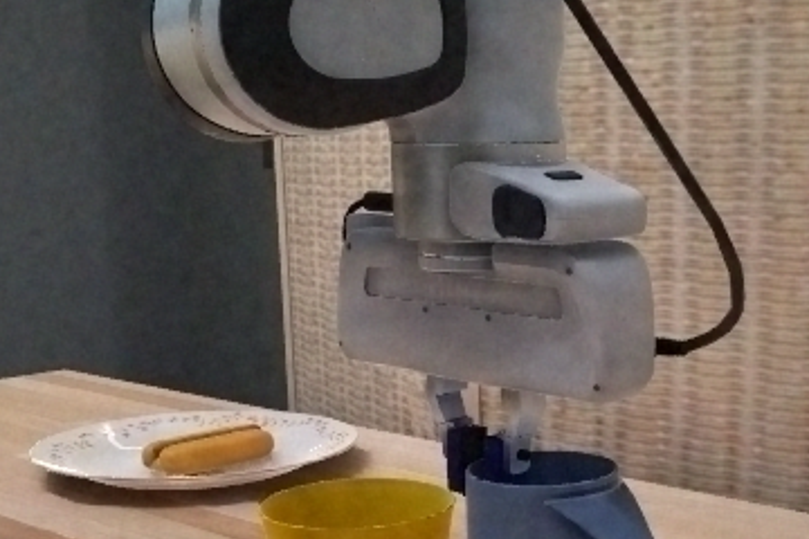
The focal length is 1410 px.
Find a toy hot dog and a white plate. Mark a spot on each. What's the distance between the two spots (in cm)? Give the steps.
Toy hot dog: at (232, 441), depth: about 114.6 cm
White plate: at (122, 468), depth: about 115.3 cm
Gap in the image plane: about 9.4 cm
Depth gap = 115.3 - 114.6 = 0.7 cm
Distance = sqrt(gap in the image plane^2 + depth gap^2) = sqrt(9.4^2 + 0.7^2) = 9.4 cm
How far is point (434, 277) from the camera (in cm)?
72.6
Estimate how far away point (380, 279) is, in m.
0.755
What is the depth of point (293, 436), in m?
1.228
